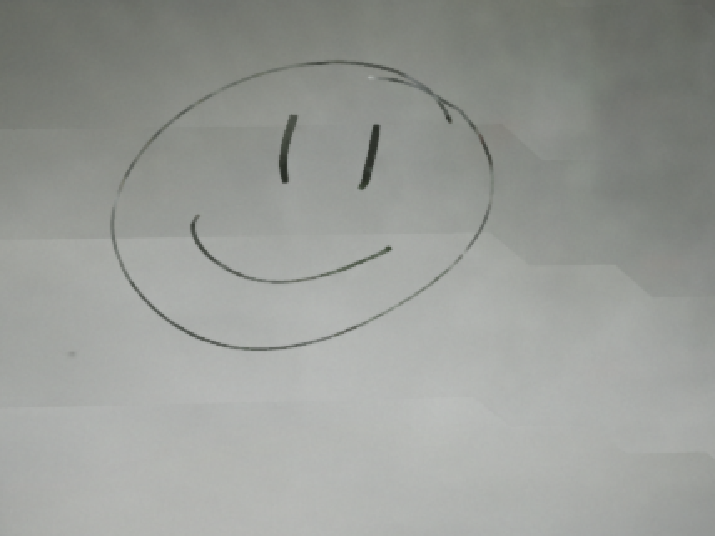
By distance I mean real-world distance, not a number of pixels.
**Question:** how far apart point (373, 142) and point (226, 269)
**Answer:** about 0.12 meters

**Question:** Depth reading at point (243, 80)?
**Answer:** about 1.17 meters

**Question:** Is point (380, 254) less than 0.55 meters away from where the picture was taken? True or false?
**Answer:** false

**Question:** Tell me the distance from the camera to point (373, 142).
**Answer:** about 1.20 meters

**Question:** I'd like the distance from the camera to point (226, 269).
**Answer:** about 1.25 meters

